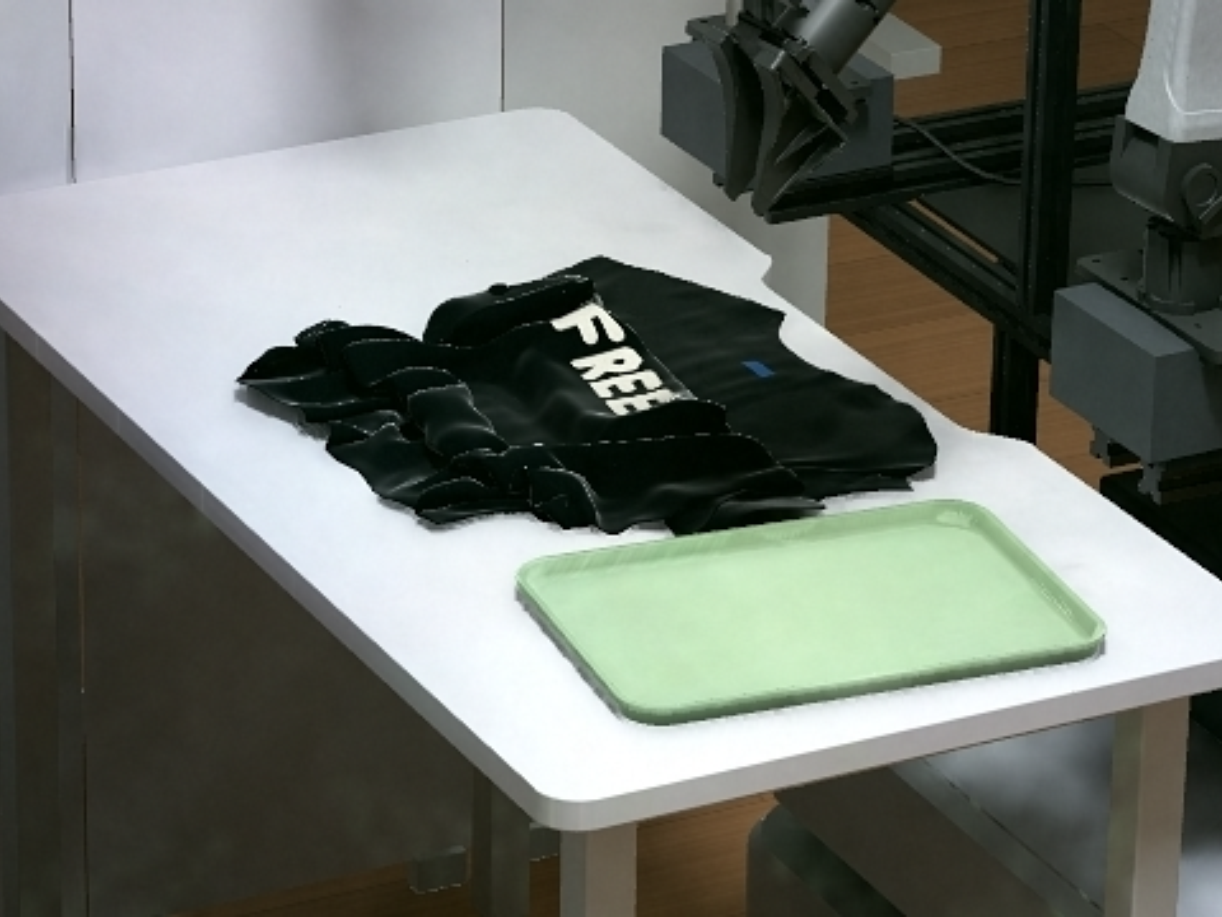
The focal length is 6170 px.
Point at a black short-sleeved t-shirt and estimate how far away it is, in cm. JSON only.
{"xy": [698, 447], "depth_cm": 459.9}
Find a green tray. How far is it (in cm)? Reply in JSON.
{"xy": [943, 625], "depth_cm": 440.1}
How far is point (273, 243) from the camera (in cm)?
503.0
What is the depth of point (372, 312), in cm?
490.4
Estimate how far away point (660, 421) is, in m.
4.626
